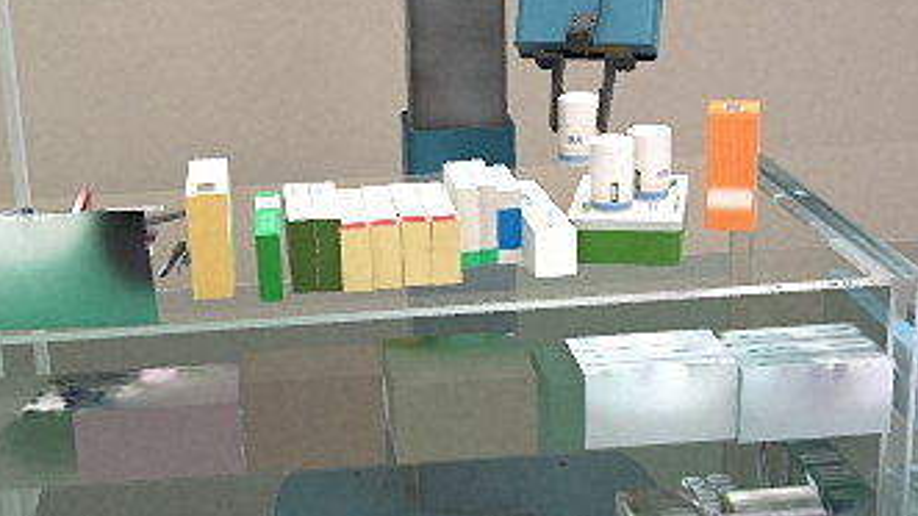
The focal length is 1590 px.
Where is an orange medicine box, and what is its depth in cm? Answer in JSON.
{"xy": [741, 117], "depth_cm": 153.1}
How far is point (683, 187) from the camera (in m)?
1.564
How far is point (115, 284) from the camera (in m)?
1.402
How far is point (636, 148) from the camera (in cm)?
150.7
